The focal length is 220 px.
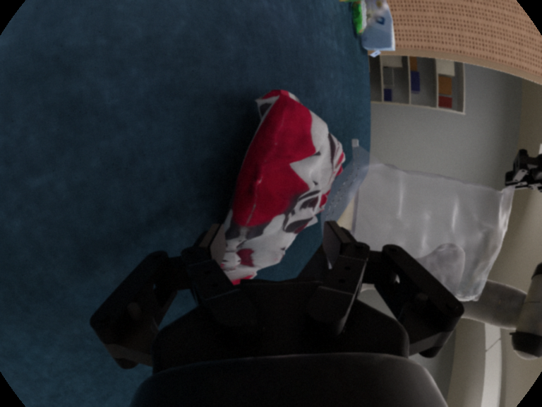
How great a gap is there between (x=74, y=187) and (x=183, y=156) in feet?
0.296

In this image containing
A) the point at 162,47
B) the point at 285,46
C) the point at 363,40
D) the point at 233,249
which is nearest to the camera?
the point at 162,47

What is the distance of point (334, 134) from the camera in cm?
44.9

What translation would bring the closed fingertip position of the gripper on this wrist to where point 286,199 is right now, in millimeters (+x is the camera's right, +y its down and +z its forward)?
(12, -25, 41)

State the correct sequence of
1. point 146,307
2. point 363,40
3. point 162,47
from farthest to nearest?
point 363,40 → point 162,47 → point 146,307

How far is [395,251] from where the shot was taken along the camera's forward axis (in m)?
0.098

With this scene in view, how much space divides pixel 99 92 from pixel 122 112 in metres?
0.023

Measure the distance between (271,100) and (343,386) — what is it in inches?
7.30

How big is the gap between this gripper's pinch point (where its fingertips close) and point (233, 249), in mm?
56

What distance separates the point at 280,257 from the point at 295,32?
31.3 centimetres

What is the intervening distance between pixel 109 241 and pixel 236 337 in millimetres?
126

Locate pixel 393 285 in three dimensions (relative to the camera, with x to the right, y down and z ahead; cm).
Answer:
(6.6, 4.4, 10.0)

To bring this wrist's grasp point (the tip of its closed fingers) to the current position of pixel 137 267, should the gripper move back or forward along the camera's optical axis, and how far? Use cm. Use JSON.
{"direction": "back", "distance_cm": 6.4}

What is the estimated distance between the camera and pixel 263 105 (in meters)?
0.175

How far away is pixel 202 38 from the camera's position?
147 millimetres

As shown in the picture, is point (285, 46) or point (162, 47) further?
point (285, 46)

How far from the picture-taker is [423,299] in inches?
2.45

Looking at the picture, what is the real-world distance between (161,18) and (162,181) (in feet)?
0.434

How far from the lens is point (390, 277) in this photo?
9.9 cm

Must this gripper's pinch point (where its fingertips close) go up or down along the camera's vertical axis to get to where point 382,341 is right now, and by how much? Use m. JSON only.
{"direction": "down", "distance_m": 0.019}

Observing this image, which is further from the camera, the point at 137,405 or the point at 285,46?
the point at 285,46

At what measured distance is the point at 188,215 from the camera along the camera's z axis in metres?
0.182

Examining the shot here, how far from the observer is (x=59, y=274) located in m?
0.091

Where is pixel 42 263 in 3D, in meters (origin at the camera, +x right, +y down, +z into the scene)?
(-0.144, 0.038, 0.080)

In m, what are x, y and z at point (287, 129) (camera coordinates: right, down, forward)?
(0.013, -0.060, 0.170)

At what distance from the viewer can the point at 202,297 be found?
6.6 centimetres
